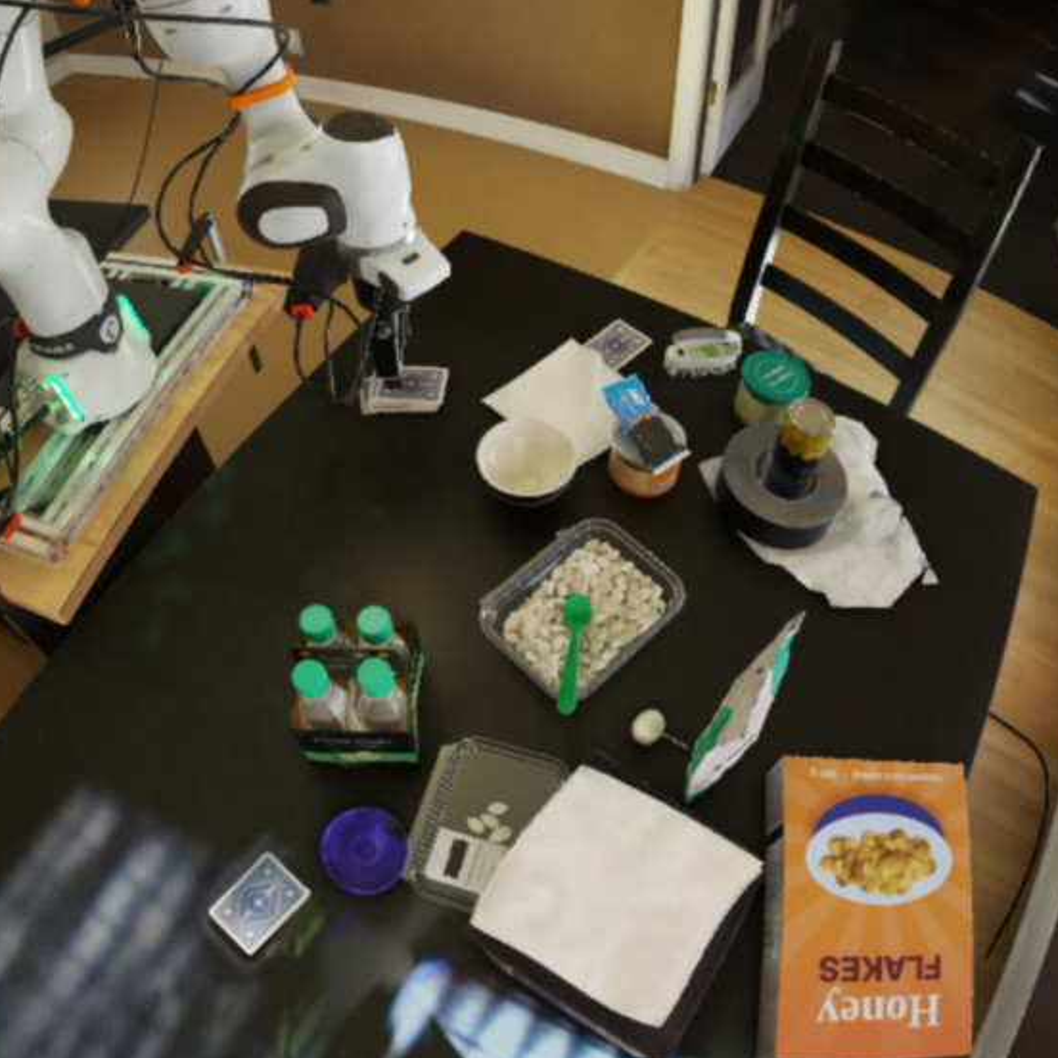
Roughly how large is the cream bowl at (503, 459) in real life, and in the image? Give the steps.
Actual span ~ 11.3 cm
Edge pixels: (477, 461), (576, 461)
Span in pixels = 576 - 477 = 99 px
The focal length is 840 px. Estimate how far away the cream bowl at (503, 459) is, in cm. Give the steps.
Distance = focal length * actual span / span in pixels = 840 * 11.3 / 99 = 95.9 cm
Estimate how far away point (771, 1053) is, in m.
0.629
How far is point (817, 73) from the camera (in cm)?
107.5
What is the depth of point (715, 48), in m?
2.058
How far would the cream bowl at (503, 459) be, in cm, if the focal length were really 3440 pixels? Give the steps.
Distance = focal length * actual span / span in pixels = 3440 * 11.3 / 99 = 392.6 cm
